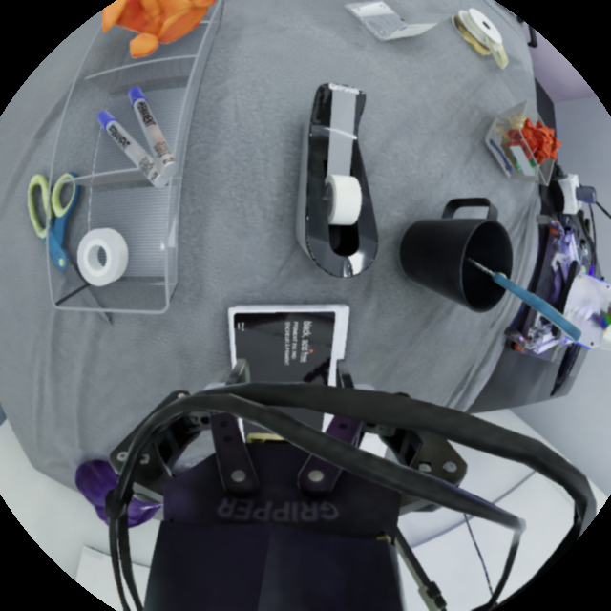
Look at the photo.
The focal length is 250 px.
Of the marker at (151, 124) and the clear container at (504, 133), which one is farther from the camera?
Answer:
the clear container
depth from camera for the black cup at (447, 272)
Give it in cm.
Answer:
17.9 centimeters
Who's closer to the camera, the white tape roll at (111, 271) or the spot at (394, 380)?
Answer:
the white tape roll at (111, 271)
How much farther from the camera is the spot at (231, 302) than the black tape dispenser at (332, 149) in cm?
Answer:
7.2 centimeters
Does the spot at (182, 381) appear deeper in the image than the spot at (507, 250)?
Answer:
yes
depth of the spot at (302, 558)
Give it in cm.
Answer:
3.0 centimeters
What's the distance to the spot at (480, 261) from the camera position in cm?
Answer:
21.5 centimeters
